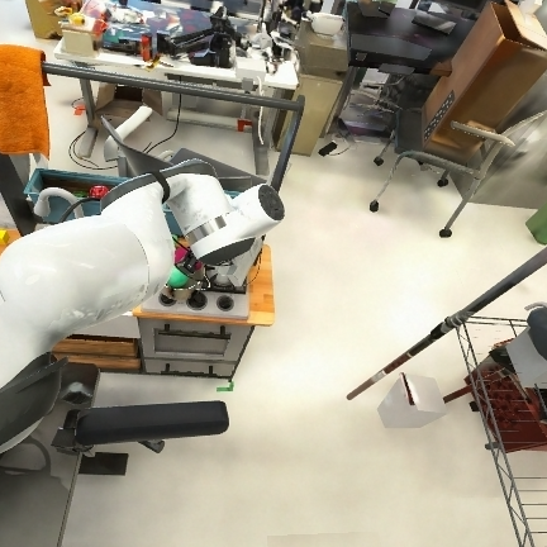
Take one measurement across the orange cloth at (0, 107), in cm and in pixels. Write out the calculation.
Real size ≈ 22.2 cm
Edge pixels: (0, 153), (2, 44)
Size in the image = √((2 − 0)² + (153 − 44)²) = 109 px
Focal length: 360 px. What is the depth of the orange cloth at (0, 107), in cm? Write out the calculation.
Depth = focal length × real size / size in the image = 360 × 22.2 / 109 = 73.3 cm
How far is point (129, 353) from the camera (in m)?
1.21
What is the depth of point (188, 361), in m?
1.27
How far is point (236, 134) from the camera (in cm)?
246.1
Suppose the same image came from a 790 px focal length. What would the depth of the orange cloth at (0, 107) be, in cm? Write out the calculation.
Depth = focal length × real size / size in the image = 790 × 22.2 / 109 = 160.9 cm
